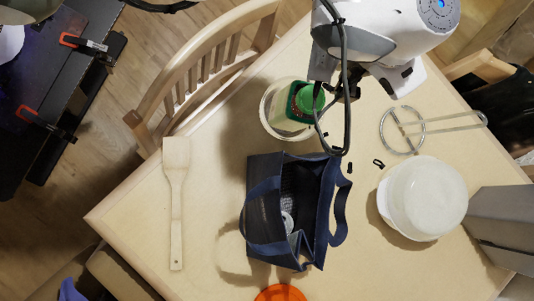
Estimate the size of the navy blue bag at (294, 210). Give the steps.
True size ≈ 21.9 cm
Edge pixels: (289, 268), (300, 154)
Apparent size = √((300 - 289)² + (268 - 154)²) = 115 px
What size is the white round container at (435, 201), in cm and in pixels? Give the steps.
True size ≈ 19.3 cm
Edge pixels: (406, 158), (444, 234)
Apparent size = √((444 - 406)² + (234 - 158)²) = 85 px
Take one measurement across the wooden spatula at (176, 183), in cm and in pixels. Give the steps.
True size ≈ 30.1 cm
Edge pixels: (176, 136), (176, 270)
Apparent size = 270 - 136 = 134 px
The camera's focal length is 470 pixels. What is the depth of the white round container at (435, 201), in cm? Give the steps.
Distance = focal length × true size / apparent size = 470 × 19.3 / 85 = 106.7 cm
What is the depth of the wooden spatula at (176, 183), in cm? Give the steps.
Distance = focal length × true size / apparent size = 470 × 30.1 / 134 = 105.6 cm
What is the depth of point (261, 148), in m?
1.12
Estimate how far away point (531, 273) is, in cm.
112.1
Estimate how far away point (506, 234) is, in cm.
109.2
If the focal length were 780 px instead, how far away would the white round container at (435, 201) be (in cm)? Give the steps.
Distance = focal length × true size / apparent size = 780 × 19.3 / 85 = 177.1 cm
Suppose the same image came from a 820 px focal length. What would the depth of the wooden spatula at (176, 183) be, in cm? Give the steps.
Distance = focal length × true size / apparent size = 820 × 30.1 / 134 = 184.2 cm
